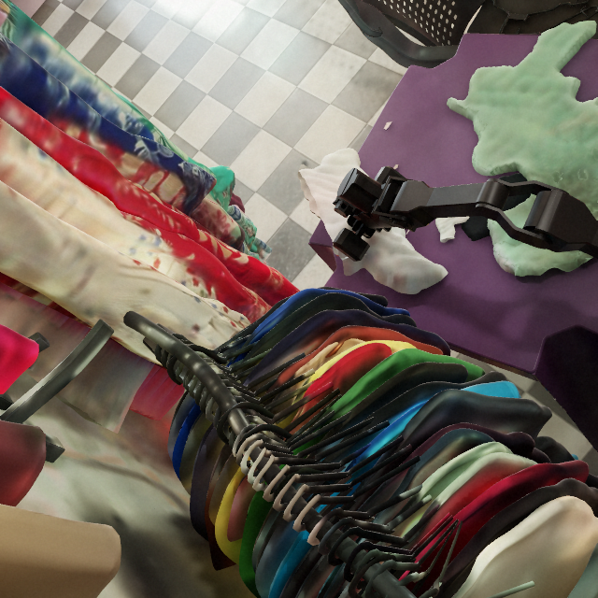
depth check: the spot at 93,557 vs the spot at 10,306, which is farther
Answer: Ranking the spot at 93,557 and the spot at 10,306 by depth, the farther comes out as the spot at 10,306.
depth check: the spot at 587,521 vs the spot at 596,103, which is farther
Answer: Ranking the spot at 587,521 and the spot at 596,103 by depth, the farther comes out as the spot at 596,103.
depth check: the spot at 292,495 vs the spot at 208,170, which is farther
Answer: Ranking the spot at 292,495 and the spot at 208,170 by depth, the farther comes out as the spot at 208,170.
Find the depth of the spot at 78,545.
Answer: In this image, the depth of the spot at 78,545 is roughly 0.609 metres.
Checking: how far is the spot at 78,545 from the spot at 292,495?
Answer: The straight-line distance between the spot at 78,545 and the spot at 292,495 is 0.269 metres.
